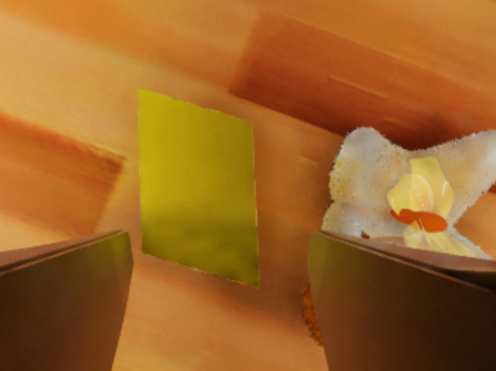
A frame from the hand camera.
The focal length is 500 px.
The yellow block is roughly 3 cm across.
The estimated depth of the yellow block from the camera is 12 cm.
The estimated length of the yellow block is 4 cm.
